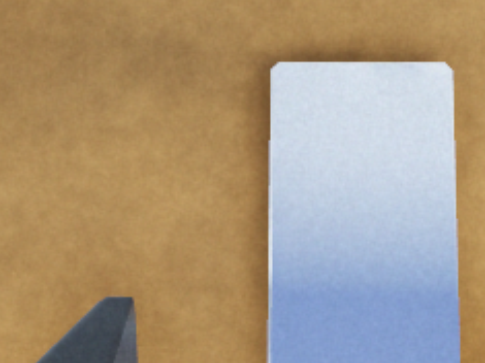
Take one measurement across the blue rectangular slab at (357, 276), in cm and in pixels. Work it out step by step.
Real size ≈ 2.3 cm
Opposite edges: (268, 276), (457, 276)
Size in pixels = 457 - 268 = 189 px
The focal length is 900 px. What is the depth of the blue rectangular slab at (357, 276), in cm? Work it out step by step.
Distance = focal length · real size / size in pixels = 900 · 2.3 / 189 = 11.0 cm
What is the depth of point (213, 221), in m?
0.112
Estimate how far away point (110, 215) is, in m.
0.113
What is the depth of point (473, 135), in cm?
11.2
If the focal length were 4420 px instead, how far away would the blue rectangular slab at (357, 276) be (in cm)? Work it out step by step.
Distance = focal length · real size / size in pixels = 4420 · 2.3 / 189 = 53.8 cm
